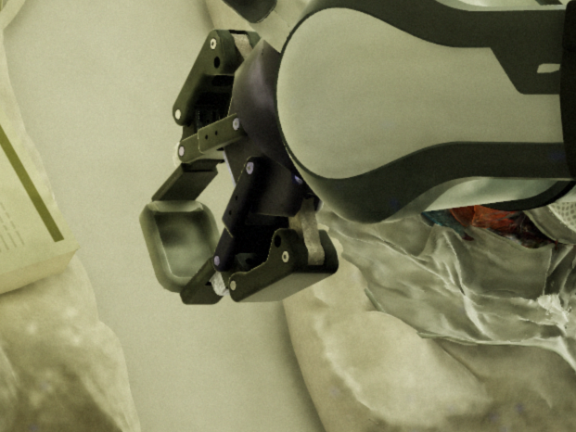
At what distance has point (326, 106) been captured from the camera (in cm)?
84.3

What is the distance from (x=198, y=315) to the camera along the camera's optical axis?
4.257ft

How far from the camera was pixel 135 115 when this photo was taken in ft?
4.523

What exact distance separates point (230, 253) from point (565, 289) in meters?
0.318

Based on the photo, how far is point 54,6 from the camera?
140.9 cm

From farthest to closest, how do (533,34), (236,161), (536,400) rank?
(536,400), (236,161), (533,34)

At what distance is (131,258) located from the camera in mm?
1303

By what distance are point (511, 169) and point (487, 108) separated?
2.3 centimetres

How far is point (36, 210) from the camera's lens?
3.843 feet

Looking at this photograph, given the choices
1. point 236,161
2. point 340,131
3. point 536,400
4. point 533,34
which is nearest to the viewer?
point 533,34

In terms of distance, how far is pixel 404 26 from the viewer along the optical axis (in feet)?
2.706

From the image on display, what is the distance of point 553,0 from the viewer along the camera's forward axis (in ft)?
2.854

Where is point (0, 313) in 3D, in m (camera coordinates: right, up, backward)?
(-0.148, -0.050, -1.150)

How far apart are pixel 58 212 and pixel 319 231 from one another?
0.575 ft

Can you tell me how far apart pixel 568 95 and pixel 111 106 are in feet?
2.093

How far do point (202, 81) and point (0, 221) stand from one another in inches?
5.24

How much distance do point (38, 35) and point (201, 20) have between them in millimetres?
125

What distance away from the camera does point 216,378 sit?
4.178 ft

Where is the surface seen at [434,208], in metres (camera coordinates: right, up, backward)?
(0.057, 0.003, -0.871)

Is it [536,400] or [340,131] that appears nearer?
[340,131]

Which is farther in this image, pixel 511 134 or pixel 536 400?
pixel 536 400

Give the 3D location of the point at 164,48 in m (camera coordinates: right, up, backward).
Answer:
(-0.079, 0.107, -1.428)

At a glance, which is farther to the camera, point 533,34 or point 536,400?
point 536,400
